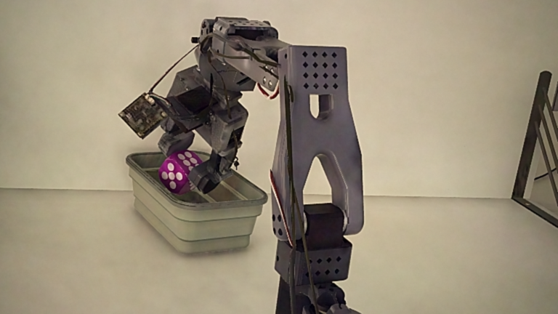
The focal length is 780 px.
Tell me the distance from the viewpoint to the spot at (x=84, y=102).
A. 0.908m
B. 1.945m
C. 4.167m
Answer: A
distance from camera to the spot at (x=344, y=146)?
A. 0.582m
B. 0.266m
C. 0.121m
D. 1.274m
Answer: A
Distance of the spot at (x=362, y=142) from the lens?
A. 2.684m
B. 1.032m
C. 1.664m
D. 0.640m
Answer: B
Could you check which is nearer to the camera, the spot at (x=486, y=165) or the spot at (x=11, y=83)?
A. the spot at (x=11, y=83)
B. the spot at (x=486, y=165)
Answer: A
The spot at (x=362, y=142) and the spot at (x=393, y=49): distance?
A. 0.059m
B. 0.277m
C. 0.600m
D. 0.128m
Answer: D
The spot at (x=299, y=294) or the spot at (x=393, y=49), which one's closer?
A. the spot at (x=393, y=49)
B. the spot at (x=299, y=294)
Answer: B
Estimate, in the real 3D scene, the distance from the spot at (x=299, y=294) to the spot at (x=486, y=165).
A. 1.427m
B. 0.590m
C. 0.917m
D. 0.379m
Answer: B
